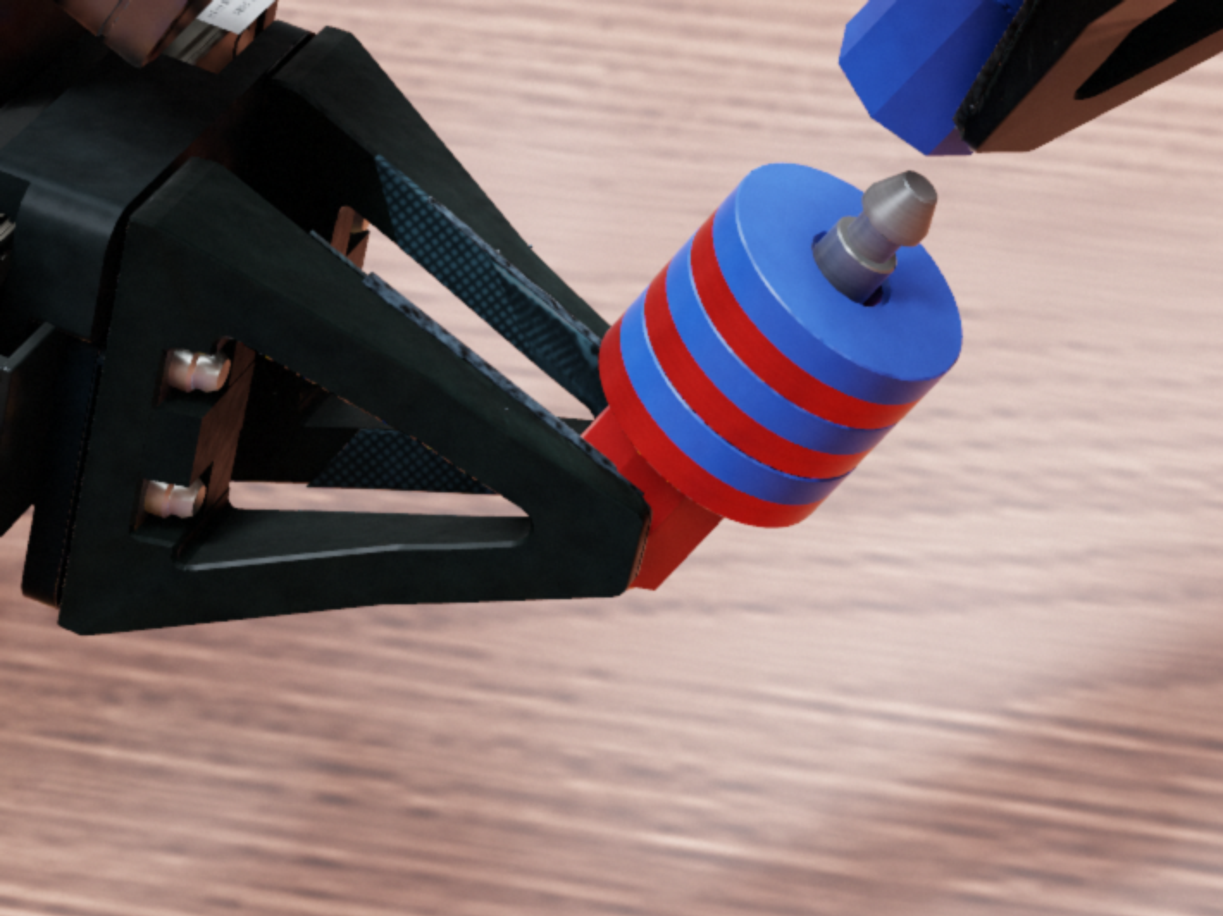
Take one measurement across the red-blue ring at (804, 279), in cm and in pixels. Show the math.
Actual size ≈ 3.8 cm
Opposite edges: (720, 203), (928, 390)
Size in pixels = √((928 - 720)² + (390 - 203)²) = 280 px
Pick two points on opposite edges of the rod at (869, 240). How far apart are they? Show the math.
Actual size ≈ 1.9 cm
Opposite edges: (830, 283), (928, 179)
Size in pixels = √((928 - 830)² + (283 - 179)²) = 143 px
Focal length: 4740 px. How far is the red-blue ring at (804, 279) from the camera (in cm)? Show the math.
Distance from the camera = focal length × actual size / size in pixels = 4740 × 3.8 / 280 = 64.3 cm
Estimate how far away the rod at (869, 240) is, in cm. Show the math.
Distance from the camera = focal length × actual size / size in pixels = 4740 × 1.9 / 143 = 63.0 cm
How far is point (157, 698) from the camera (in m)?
0.81
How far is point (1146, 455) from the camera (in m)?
0.84
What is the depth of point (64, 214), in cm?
62.9
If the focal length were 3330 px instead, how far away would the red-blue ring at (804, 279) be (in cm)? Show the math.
Distance from the camera = focal length × actual size / size in pixels = 3330 × 3.8 / 280 = 45.2 cm
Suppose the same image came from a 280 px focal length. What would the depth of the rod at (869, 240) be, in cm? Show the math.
Distance from the camera = focal length × actual size / size in pixels = 280 × 1.9 / 143 = 3.7 cm
